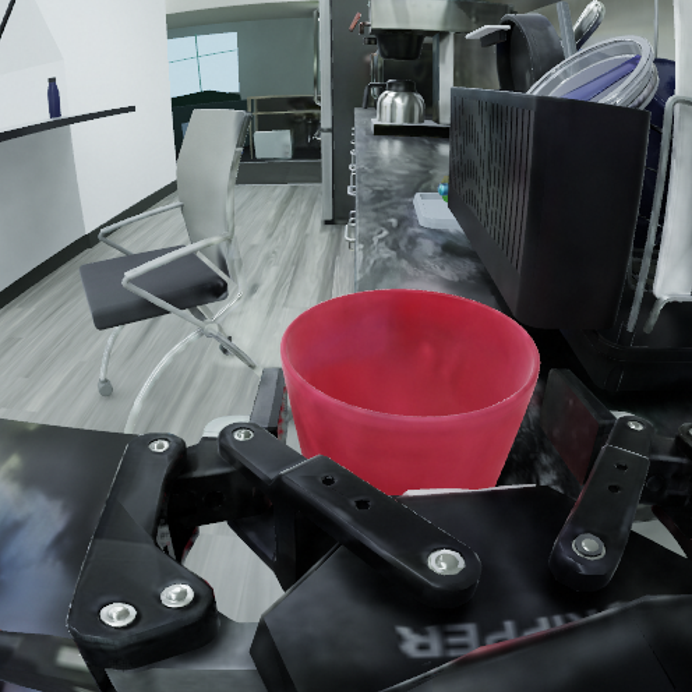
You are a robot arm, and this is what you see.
**Question:** Of pixel (50, 389) and pixel (426, 7), which is a longer way from the camera?
**Answer:** pixel (50, 389)

**Question:** Could you estimate how much farther the office chair at pixel (215, 162) is from the camera than pixel (350, 618)?
**Answer:** 1.29 meters

**Question:** How far into the scene is pixel (251, 588), counting from the camera?
**Answer:** 1.08 meters

